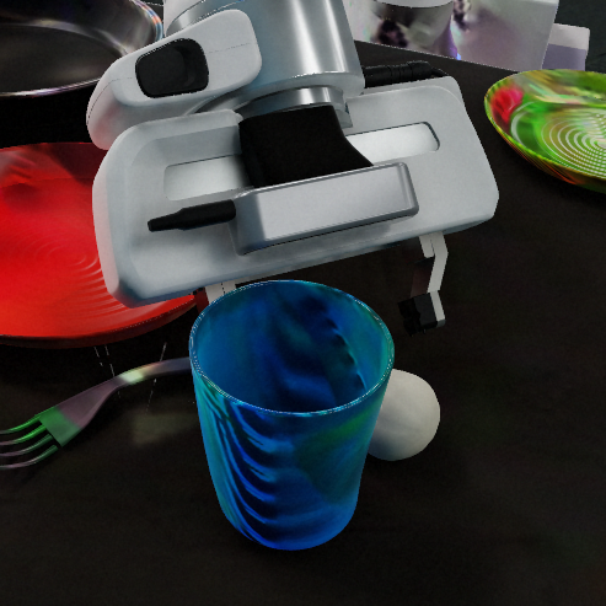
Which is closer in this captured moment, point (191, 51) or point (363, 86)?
point (191, 51)

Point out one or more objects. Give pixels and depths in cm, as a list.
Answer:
- green plate (582,145): 65.2 cm
- fork (63,414): 40.3 cm
- blue cup (291,411): 38.4 cm

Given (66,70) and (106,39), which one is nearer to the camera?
(66,70)

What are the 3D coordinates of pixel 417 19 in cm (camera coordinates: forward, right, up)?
(89.4, 11.6, 28.7)

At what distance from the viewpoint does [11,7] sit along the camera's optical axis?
73.5cm

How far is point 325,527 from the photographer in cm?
34.8

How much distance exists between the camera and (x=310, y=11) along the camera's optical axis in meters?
0.399

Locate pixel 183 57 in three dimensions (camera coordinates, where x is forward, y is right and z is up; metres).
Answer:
(0.385, -0.051, 0.106)

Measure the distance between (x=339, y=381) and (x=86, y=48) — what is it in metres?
0.456

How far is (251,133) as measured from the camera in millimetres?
392

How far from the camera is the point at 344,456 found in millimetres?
320

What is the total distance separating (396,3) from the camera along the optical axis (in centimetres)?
88.4

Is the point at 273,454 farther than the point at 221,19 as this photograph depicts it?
No

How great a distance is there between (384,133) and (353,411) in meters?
0.182

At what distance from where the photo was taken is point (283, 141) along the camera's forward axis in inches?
15.45

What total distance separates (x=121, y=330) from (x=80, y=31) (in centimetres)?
40.0

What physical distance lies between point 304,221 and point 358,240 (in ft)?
0.161

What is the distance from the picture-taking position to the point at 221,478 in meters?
0.336
